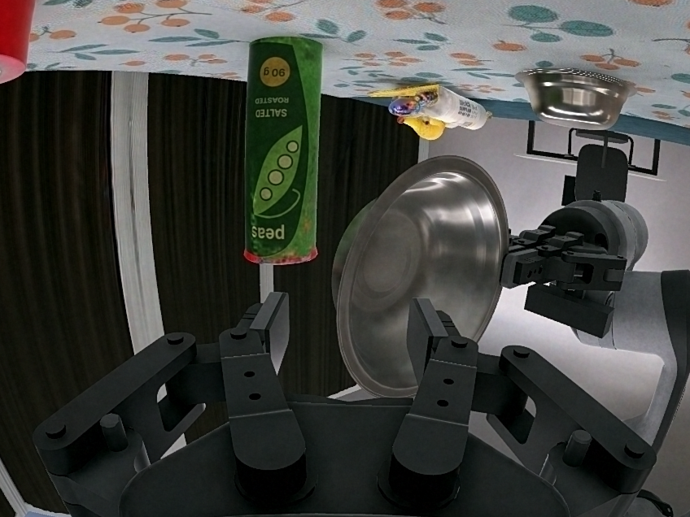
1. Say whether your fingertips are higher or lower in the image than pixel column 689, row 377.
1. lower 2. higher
2
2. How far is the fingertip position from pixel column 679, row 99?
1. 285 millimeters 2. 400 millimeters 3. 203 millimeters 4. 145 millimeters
2
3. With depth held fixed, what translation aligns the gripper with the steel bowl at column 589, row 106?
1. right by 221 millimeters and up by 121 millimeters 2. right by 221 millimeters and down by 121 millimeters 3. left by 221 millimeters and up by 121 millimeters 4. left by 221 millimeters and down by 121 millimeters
1
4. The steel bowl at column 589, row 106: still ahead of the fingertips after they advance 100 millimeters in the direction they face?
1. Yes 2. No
1
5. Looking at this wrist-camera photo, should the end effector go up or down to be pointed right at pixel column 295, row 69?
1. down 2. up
2
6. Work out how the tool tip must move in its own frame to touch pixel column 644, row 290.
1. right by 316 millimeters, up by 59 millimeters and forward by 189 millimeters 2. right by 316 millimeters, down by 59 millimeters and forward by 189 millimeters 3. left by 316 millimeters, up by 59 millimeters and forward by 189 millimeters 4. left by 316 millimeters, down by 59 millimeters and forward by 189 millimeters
2
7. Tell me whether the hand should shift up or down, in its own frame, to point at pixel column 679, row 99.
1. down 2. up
2
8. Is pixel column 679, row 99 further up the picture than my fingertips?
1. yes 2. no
1
